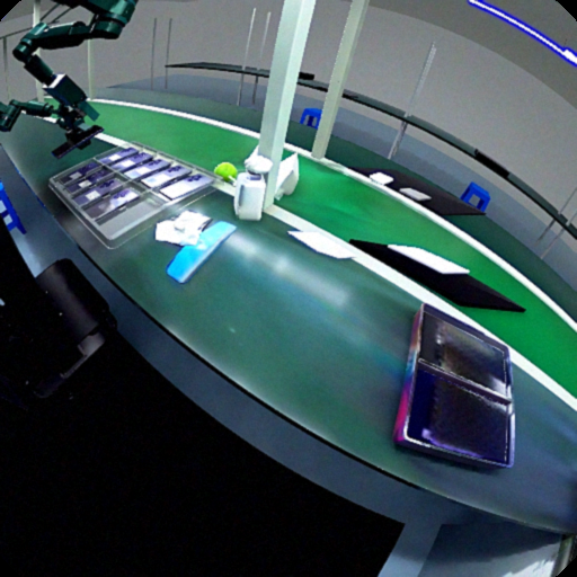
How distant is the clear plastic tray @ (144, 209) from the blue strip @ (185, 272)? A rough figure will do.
approximately 11 in
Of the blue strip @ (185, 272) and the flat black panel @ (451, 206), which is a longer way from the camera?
the flat black panel
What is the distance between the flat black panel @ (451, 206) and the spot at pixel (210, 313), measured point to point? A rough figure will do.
approximately 47 in
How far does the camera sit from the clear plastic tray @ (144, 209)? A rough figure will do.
approximately 26 in
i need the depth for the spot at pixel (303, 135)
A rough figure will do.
approximately 51 in
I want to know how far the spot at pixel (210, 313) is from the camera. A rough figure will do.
approximately 20 in
